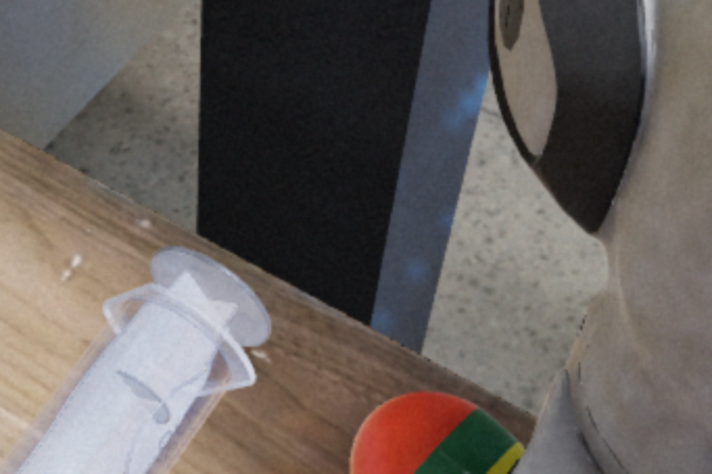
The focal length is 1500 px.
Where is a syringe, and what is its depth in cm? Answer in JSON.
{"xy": [107, 414], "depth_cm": 50.4}
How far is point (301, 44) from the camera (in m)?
0.86
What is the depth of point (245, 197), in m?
1.00
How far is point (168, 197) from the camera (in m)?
1.72
